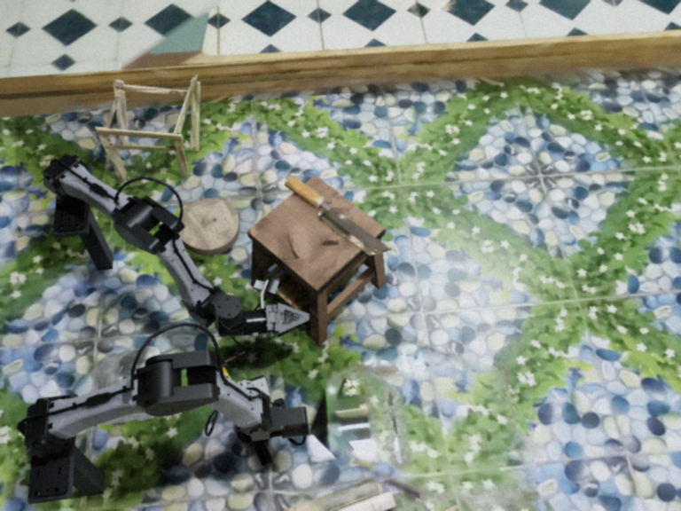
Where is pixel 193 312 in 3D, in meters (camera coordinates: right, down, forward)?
(-0.332, 0.129, 1.634)

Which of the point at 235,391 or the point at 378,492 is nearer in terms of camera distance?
the point at 235,391

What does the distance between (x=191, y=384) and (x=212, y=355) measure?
0.212ft

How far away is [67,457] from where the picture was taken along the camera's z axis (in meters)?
1.413

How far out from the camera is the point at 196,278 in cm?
158.9

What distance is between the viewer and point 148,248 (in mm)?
1487

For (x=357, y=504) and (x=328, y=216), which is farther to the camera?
(x=328, y=216)

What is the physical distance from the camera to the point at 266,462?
1695mm

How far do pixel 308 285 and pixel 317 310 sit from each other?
9.6 centimetres

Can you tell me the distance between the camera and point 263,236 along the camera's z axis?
1.755 m

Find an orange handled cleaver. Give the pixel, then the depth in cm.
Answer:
[314,197], 178.2 cm

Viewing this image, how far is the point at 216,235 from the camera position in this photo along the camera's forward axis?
6.683ft

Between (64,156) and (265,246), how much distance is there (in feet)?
1.650

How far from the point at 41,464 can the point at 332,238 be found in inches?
31.50

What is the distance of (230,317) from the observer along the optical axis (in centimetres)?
155.2

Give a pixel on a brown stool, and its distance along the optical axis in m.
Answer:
(320,267), 1.708 m

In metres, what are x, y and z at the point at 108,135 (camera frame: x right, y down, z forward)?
(-0.638, -0.331, 1.988)

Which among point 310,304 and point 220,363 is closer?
point 220,363

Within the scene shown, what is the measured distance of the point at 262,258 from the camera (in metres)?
1.836
